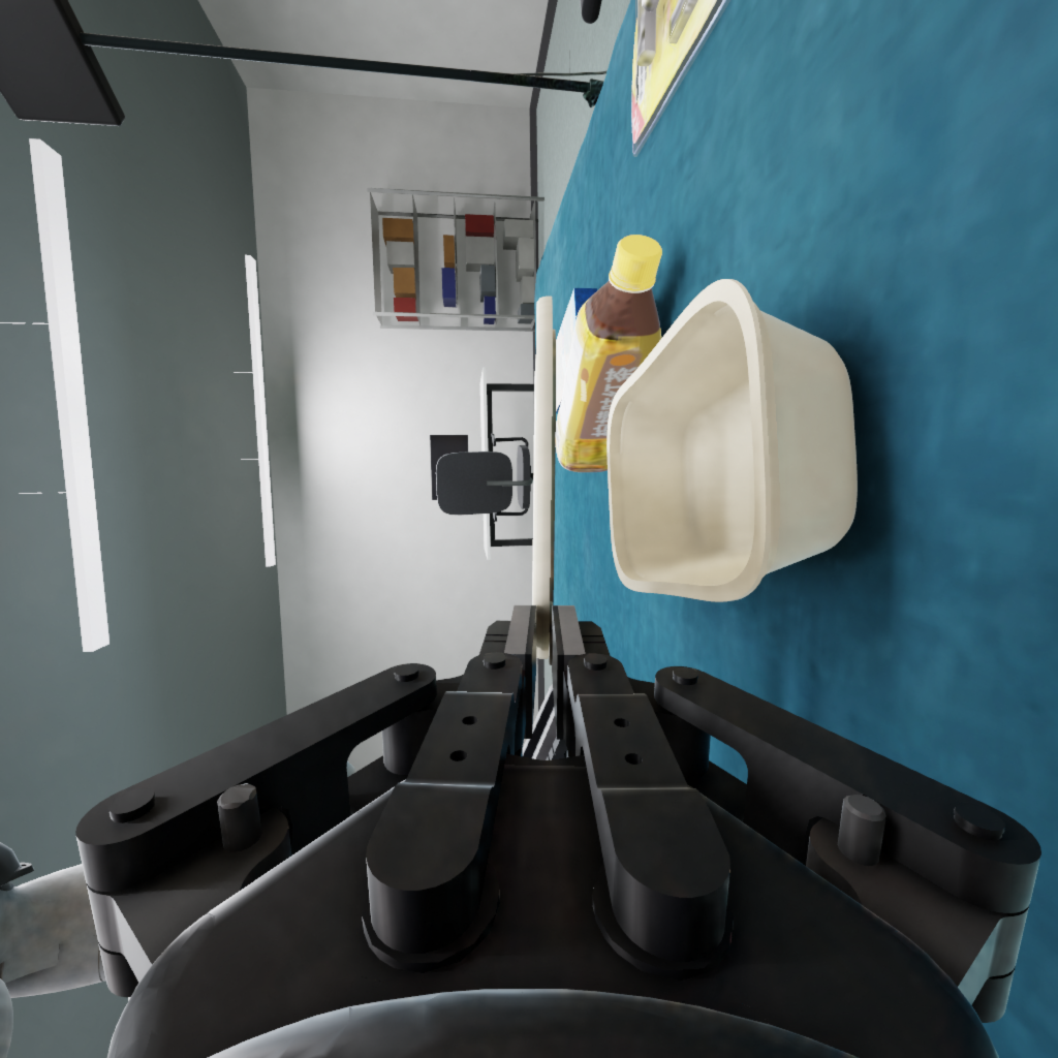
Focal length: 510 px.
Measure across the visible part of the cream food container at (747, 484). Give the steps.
Actual span ≈ 12.1 cm
Edges: (723, 279), (738, 599)
Span in the image = √((738 - 723)² + (599 - 279)²) = 320 px
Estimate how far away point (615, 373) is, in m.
0.391
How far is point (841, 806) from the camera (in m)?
0.075
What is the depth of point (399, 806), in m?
0.060
